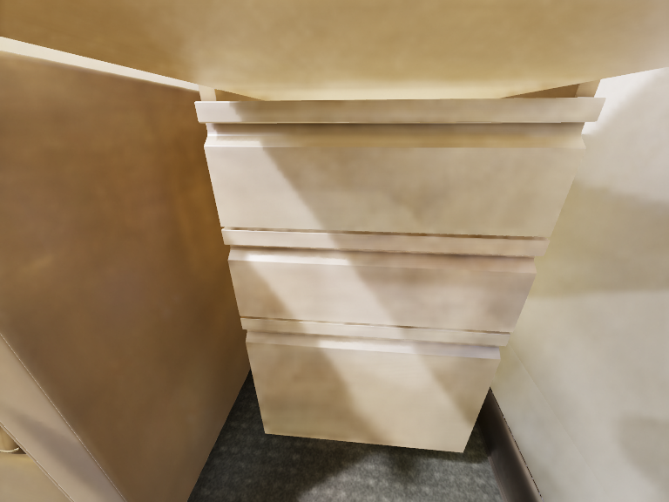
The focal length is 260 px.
Please report the distance between the lens and the drawer at <341, 159>. Use metres. No need to be exact. Digits only. 0.27
Which is further into the scene, the spot at <616, 229> or the spot at <659, 397>? spot at <616, 229>
What's the camera's distance to the spot at <75, 325>, in metres? No need to be exact. Digits only. 0.26
Taking depth into account, what's the distance between the spot at <659, 397> and the drawer at <341, 159>, in metres? No need to be exact. Digits only. 0.40
Give me the range from the camera to the spot at <43, 267>. Use metres. No need to be exact. Digits only. 0.23
Next, the distance between the spot at <541, 209> and the spot at <616, 229>. Use metres. No need to be exact. Digits only. 0.12
What is the distance between the spot at <59, 251> and the spot at <75, 325>, measured point to point, in metres? No need to be exact. Digits only. 0.07
From where this photo was taken, how far away is the spot at <541, 209>, in metres? No need to be exact. Digits only. 0.28
